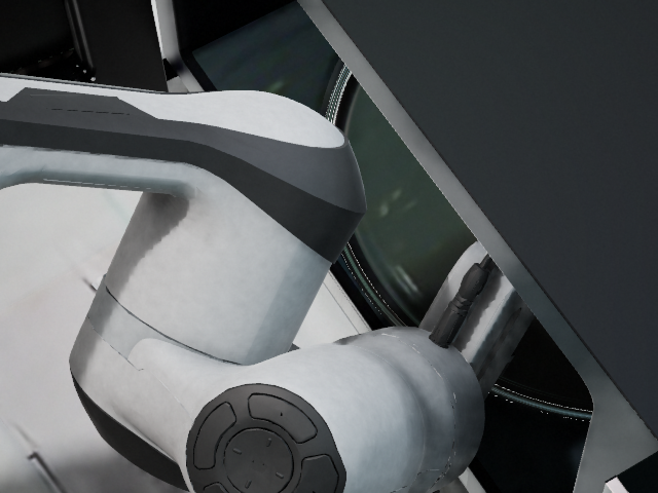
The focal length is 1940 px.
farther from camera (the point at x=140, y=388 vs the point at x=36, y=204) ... the point at x=36, y=204
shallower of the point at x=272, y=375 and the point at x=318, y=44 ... the point at x=272, y=375
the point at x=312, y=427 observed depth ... 83.6 centimeters
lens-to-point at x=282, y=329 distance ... 90.9 centimeters
